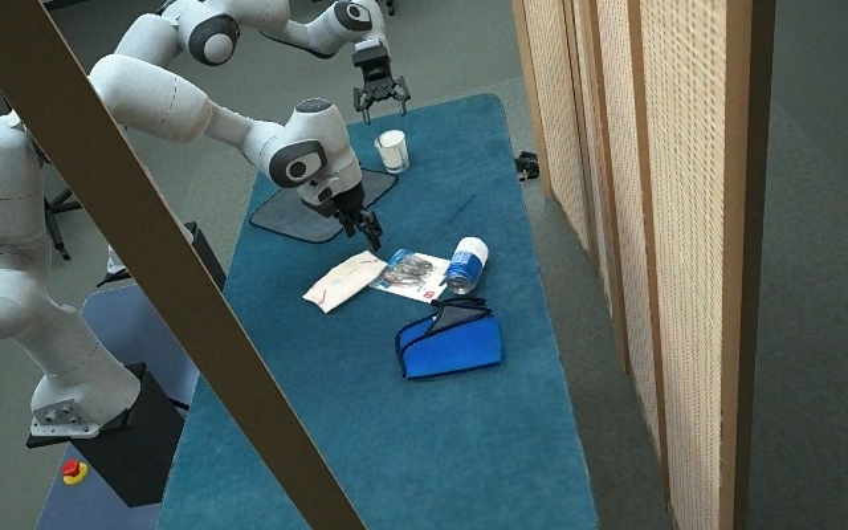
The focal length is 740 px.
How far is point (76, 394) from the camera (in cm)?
140.2
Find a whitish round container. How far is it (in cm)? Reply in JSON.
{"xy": [398, 150], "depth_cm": 186.1}
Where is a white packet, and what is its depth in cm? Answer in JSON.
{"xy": [329, 293], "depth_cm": 156.3}
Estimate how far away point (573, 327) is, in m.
2.311
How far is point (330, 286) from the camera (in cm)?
157.3
